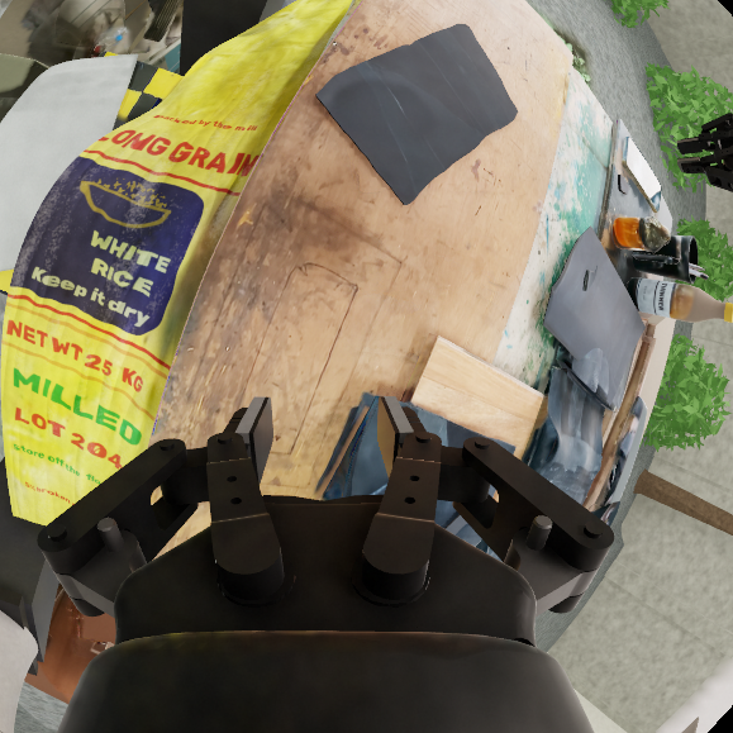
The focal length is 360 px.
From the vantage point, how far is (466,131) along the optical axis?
0.991ft

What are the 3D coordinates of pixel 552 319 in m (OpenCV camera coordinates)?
(0.241, -0.059, 0.421)

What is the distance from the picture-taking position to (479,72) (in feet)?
0.958

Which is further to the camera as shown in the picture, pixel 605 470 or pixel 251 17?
pixel 605 470

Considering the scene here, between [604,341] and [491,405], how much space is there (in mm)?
243

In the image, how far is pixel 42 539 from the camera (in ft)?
0.165

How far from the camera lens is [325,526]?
0.244 ft

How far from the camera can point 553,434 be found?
0.415 m

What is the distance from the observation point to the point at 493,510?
10.6 centimetres

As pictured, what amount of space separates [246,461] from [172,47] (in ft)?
3.328

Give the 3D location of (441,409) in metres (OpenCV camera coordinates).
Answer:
(0.075, 0.043, 0.352)

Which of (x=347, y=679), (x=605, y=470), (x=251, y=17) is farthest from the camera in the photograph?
(x=605, y=470)

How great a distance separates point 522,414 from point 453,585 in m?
0.409

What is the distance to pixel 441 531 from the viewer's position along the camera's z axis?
2.91 inches

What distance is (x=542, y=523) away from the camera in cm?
7.2

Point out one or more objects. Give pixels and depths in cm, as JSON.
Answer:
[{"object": "wooden board", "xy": [489, 395], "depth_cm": 38.3}, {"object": "dark grey sheet", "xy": [434, 101], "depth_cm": 27.8}, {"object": "smartphone", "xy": [647, 187], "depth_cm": 48.9}, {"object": "dark panel", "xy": [579, 315], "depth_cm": 42.8}]

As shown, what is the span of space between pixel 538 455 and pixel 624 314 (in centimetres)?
29.2

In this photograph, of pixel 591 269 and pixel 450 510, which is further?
pixel 591 269
